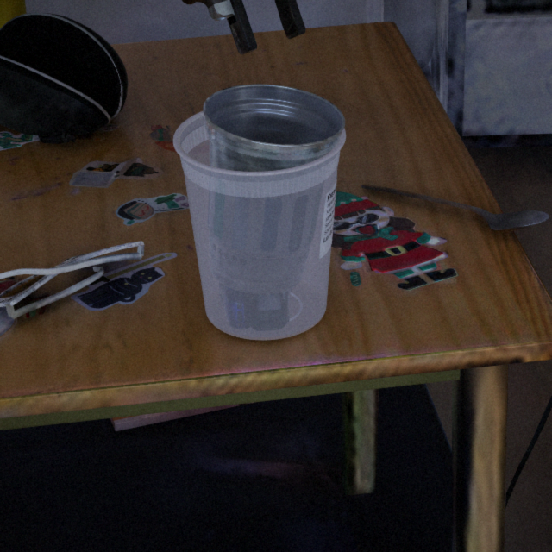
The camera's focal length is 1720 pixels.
camera-to-translucent tub @ <269, 248> distance	1.15 m
more distant: the spoon @ <518, 223> or the spot at <319, 512>	the spot at <319, 512>
the spot at <186, 427> / the black case @ <60, 52> distance	0.62 m
the spot at <432, 440> vs the black case @ <60, 52> farther	the spot at <432, 440>
depth of the spot at <12, 224>	1.36 m
the spot at <330, 426> camera depth	2.04 m
the spot at <373, 273> vs the spot at <186, 427> closest	the spot at <373, 273>
viewer distance to the spot at <409, 270>	1.28 m
